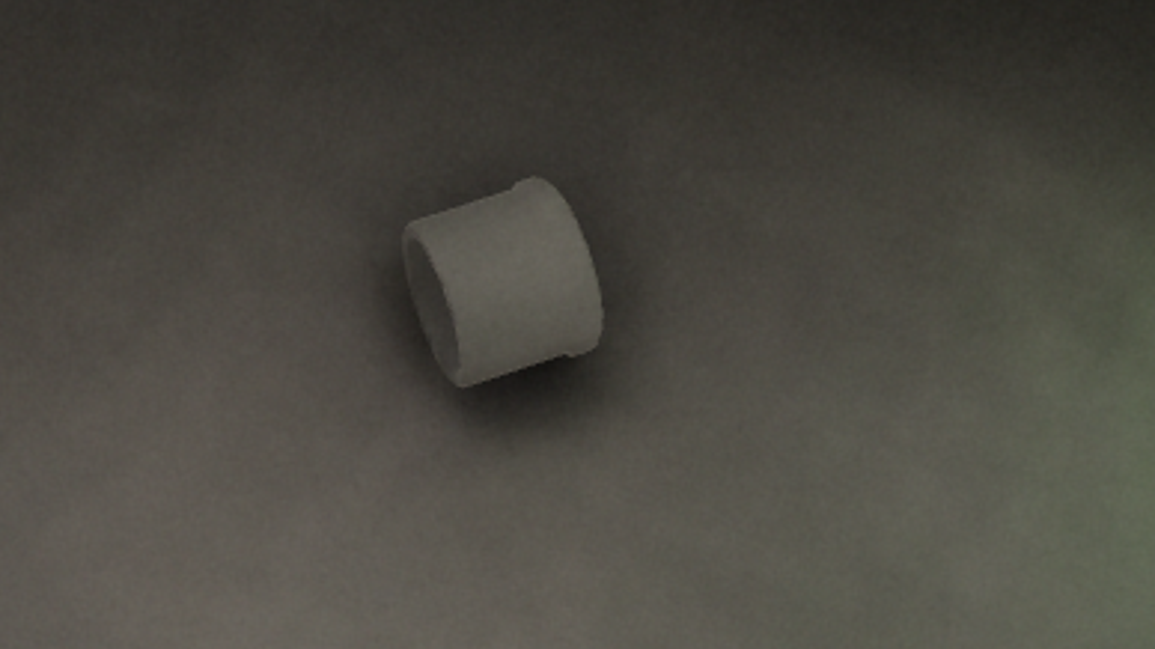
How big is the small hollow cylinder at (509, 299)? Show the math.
True size ≈ 1.9 cm
Opposite edges: (476, 201), (531, 365)
Size in pixels = √((531 − 476)² + (365 − 201)²) = 173 px
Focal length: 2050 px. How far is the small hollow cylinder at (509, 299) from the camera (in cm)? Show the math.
Distance = focal length × true size / size in pixels = 2050 × 1.9 / 173 = 22.5 cm
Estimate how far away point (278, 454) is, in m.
0.232
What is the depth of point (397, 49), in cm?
26.2
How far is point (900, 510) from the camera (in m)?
0.228
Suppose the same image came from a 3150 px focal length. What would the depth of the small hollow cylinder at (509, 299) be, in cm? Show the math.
Distance = focal length × true size / size in pixels = 3150 × 1.9 / 173 = 34.6 cm
